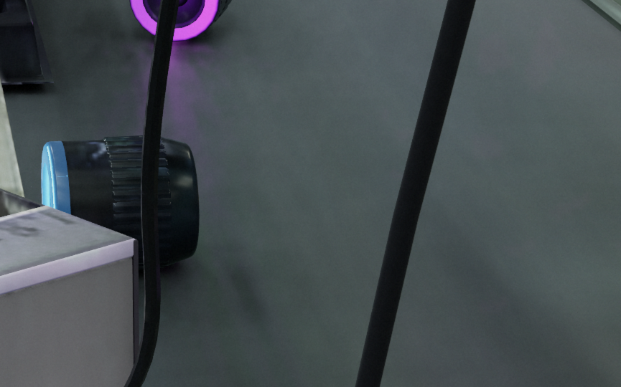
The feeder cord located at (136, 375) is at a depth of 47 centimeters.
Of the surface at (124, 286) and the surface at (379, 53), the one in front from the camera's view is the surface at (124, 286).
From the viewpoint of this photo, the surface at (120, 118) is 125 centimeters away.
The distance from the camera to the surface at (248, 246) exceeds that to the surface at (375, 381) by 77 centimeters.
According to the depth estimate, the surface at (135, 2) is 140 centimeters from the camera.
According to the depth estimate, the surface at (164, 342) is 93 centimeters from the camera.
